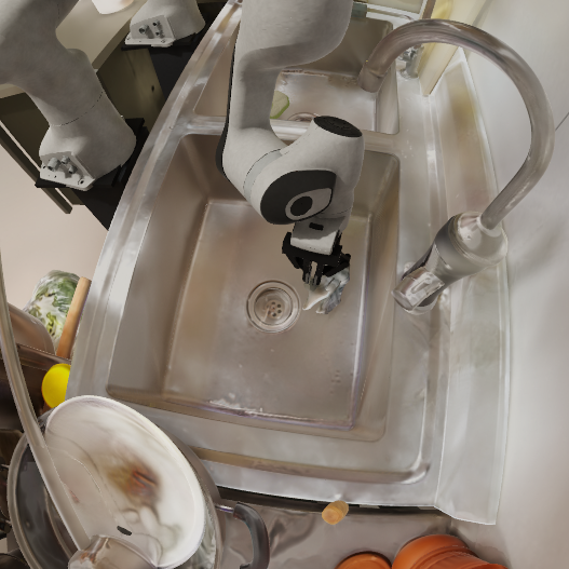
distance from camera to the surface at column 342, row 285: 73.5 cm
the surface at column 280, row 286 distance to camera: 78.7 cm
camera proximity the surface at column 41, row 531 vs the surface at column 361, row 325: the surface at column 41, row 531
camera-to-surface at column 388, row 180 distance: 66.4 cm
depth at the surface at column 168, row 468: 37.3 cm
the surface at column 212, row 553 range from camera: 37.7 cm
